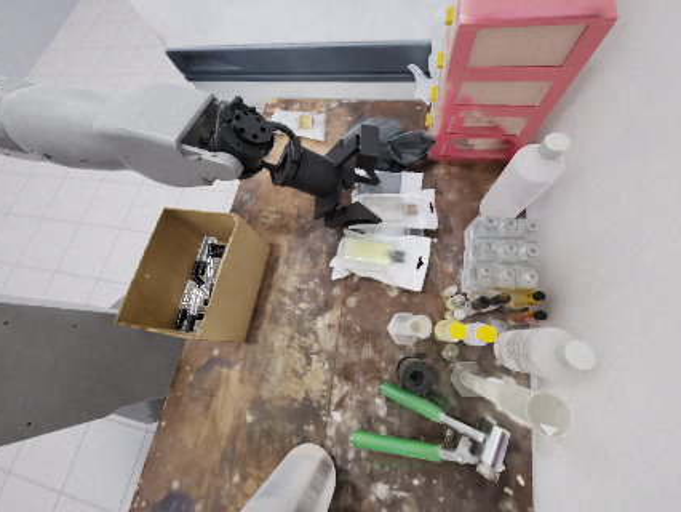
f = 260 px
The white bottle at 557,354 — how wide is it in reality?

51 mm.

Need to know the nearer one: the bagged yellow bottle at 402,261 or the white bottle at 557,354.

The white bottle.

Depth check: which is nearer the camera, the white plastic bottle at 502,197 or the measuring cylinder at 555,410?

The measuring cylinder.

